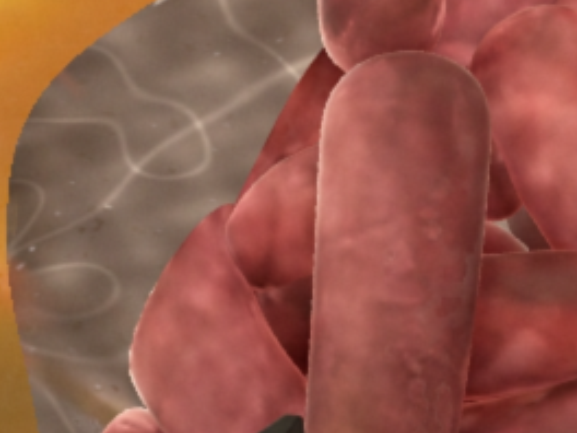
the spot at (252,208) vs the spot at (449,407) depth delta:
4.1 centimeters
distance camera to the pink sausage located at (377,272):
14.6 centimeters
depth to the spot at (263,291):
19.6 centimeters
